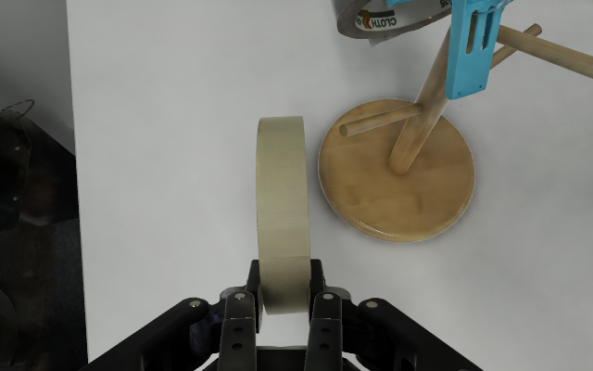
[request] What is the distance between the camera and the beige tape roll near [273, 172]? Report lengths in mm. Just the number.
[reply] 189
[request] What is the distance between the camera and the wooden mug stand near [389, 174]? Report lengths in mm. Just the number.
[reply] 415
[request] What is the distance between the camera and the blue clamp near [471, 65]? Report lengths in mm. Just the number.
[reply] 201
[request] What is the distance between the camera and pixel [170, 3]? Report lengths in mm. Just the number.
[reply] 526
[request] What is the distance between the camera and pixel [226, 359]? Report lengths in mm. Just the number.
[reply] 128
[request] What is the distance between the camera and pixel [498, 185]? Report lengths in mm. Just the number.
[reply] 425
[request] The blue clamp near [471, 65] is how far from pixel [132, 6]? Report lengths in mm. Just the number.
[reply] 477
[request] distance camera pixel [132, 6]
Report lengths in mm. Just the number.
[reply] 525
